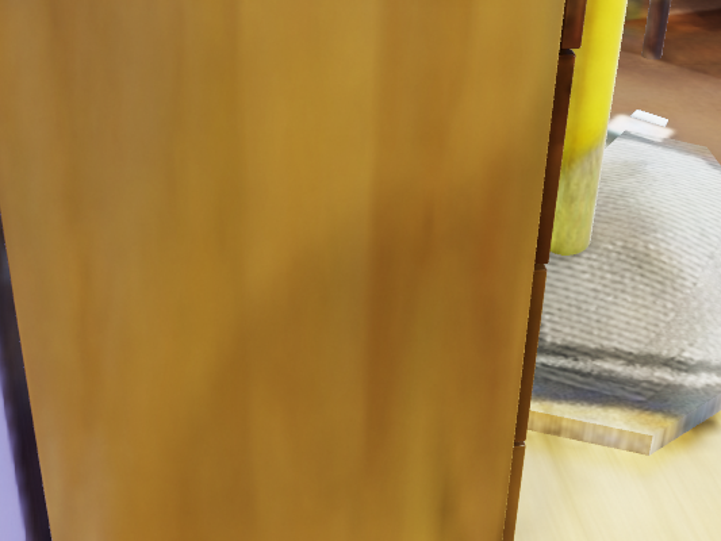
Identify the one closer to the camera: the spot at pixel (191, 441) or the spot at pixel (656, 349).
the spot at pixel (191, 441)

So is the spot at pixel (572, 6) further from the camera than 1000 mm, would you say? True or false?
false

Which is closer to the camera if you compare the spot at pixel (173, 521) and the spot at pixel (501, 61)?
the spot at pixel (501, 61)

distance the spot at pixel (191, 441) and the spot at pixel (173, 521)
(in millimeters)
approx. 86 mm

what's the real distance the spot at pixel (501, 61) to the spot at pixel (572, 6)
(in millimeters)
approx. 60 mm

What depth does the camera see the spot at pixel (390, 211) at, in millimeters?
approx. 879 mm

Please tell me the depth of the spot at pixel (503, 275) as seen from the camera. (in millimeters)
approx. 924 mm

